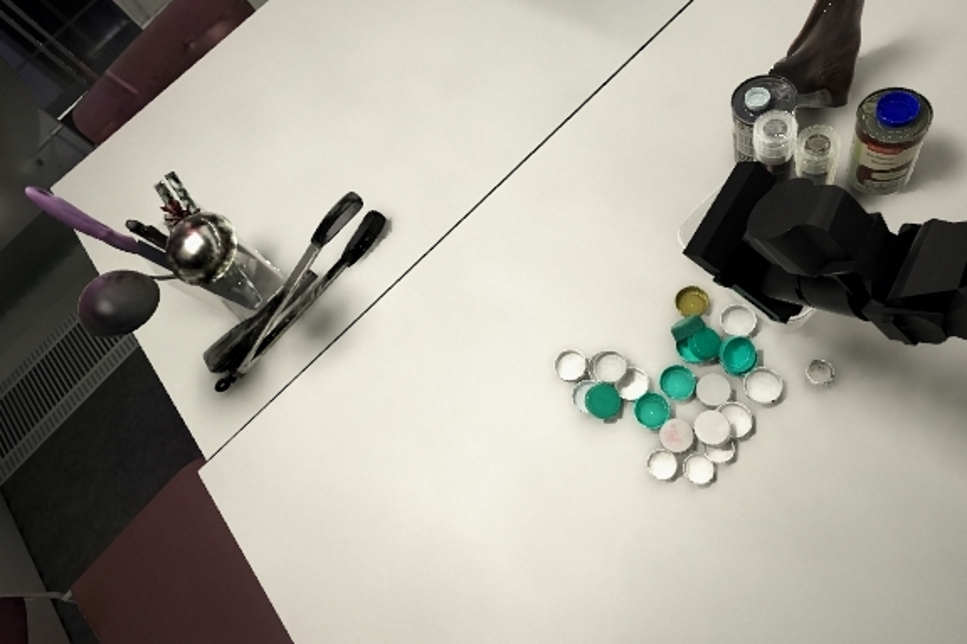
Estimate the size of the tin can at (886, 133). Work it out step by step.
Actual span: about 12.9 cm
Edges: (864, 193), (905, 87)
Apparent span = sqrt((905 - 864)^2 + (193 - 87)^2) = 114 px
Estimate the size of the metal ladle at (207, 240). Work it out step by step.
Actual span: about 8.4 cm
Edges: (174, 274), (228, 220)
Apparent span = sqrt((228 - 174)^2 + (274 - 220)^2) = 76 px
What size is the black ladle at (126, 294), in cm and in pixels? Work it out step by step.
Actual span: about 7.7 cm
Edges: (126, 269), (126, 334)
Apparent span = 334 - 269 = 65 px
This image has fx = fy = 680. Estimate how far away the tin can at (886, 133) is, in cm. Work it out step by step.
Distance = focal length * actual span / apparent span = 680 * 12.9 / 114 = 76.9 cm
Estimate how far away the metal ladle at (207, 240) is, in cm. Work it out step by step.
Distance = focal length * actual span / apparent span = 680 * 8.4 / 76 = 75.2 cm
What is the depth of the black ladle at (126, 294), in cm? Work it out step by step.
Distance = focal length * actual span / apparent span = 680 * 7.7 / 65 = 80.6 cm
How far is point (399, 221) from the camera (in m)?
1.030
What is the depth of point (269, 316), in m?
0.968
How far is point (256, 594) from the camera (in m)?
1.132
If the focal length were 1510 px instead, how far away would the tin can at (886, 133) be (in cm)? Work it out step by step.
Distance = focal length * actual span / apparent span = 1510 * 12.9 / 114 = 170.9 cm
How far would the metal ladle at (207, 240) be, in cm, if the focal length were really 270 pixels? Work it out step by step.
Distance = focal length * actual span / apparent span = 270 * 8.4 / 76 = 29.8 cm
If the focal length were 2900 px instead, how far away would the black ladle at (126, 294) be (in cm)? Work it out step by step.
Distance = focal length * actual span / apparent span = 2900 * 7.7 / 65 = 343.5 cm
